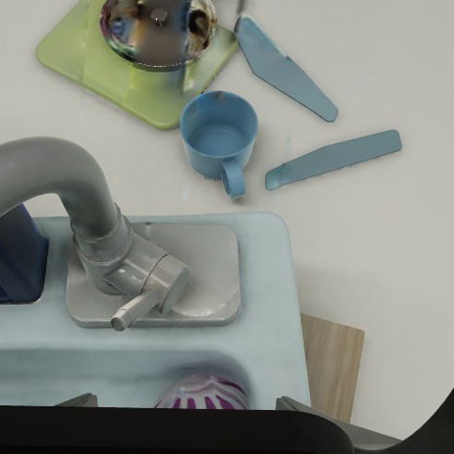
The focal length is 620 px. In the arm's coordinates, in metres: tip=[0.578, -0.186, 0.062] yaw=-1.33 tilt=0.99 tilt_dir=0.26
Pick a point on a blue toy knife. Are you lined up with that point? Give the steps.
Blue toy knife: pixel (280, 178)
Spot straight below the gripper: (198, 451)
Offset right in the picture ≈ 0.059 m
Offset up in the picture ≈ 0.193 m
Picture right, in the arm's axes = (cos(yaw), sin(yaw)) = (cos(-1.33), sin(-1.33)) = (0.238, -0.971)
Picture up, in the arm's axes = (-sin(yaw), cos(yaw)) = (0.971, 0.238)
Move = offset right × picture right + offset up × picture up = 0.059 × (0.238, -0.971) + 0.193 × (0.971, 0.238) = (0.201, -0.011) m
Goal = tip + move = (0.578, -0.186) + (0.201, -0.011) = (0.779, -0.197) m
Distance to move = √(0.201² + (-0.011)²) = 0.201 m
Lined up (within 0.02 m)? 0.201 ≥ 0.02, so no
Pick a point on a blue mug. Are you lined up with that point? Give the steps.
Blue mug: pixel (214, 135)
Spot straight below the gripper: (198, 451)
Offset right in the picture ≈ 0.009 m
Offset up in the picture ≈ 0.231 m
Picture right, in the arm's axes = (cos(yaw), sin(yaw)) = (cos(-1.33), sin(-1.33)) = (0.238, -0.971)
Picture up, in the arm's axes = (-sin(yaw), cos(yaw)) = (0.971, 0.238)
Move = offset right × picture right + offset up × picture up = 0.009 × (0.238, -0.971) + 0.231 × (0.971, 0.238) = (0.226, 0.046) m
Goal = tip + move = (0.578, -0.186) + (0.226, 0.046) = (0.804, -0.140) m
Distance to move = √(0.226² + 0.046²) = 0.231 m
Lined up (within 0.02 m)? 0.231 ≥ 0.02, so no
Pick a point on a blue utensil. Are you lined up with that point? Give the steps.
Blue utensil: pixel (265, 48)
Spot straight below the gripper: (198, 451)
Offset right in the picture ≈ 0.053 m
Offset up in the picture ≈ 0.315 m
Picture right, in the arm's axes = (cos(yaw), sin(yaw)) = (cos(-1.33), sin(-1.33)) = (0.238, -0.971)
Picture up, in the arm's axes = (-sin(yaw), cos(yaw)) = (0.971, 0.238)
Move = offset right × picture right + offset up × picture up = 0.053 × (0.238, -0.971) + 0.315 × (0.971, 0.238) = (0.318, 0.024) m
Goal = tip + move = (0.578, -0.186) + (0.318, 0.024) = (0.896, -0.162) m
Distance to move = √(0.318² + 0.024²) = 0.319 m
Lined up (within 0.02 m)? 0.319 ≥ 0.02, so no
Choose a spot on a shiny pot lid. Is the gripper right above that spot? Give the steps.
Shiny pot lid: pixel (151, 26)
Spot straight below the gripper: (198, 451)
Offset right in the picture ≈ -0.041 m
Offset up in the picture ≈ 0.331 m
Picture right, in the arm's axes = (cos(yaw), sin(yaw)) = (cos(-1.33), sin(-1.33)) = (0.238, -0.971)
Picture up, in the arm's axes = (-sin(yaw), cos(yaw)) = (0.971, 0.238)
Move = offset right × picture right + offset up × picture up = -0.041 × (0.238, -0.971) + 0.331 × (0.971, 0.238) = (0.312, 0.119) m
Goal = tip + move = (0.578, -0.186) + (0.312, 0.119) = (0.890, -0.067) m
Distance to move = √(0.312² + 0.119²) = 0.334 m
Lined up (within 0.02 m)? 0.334 ≥ 0.02, so no
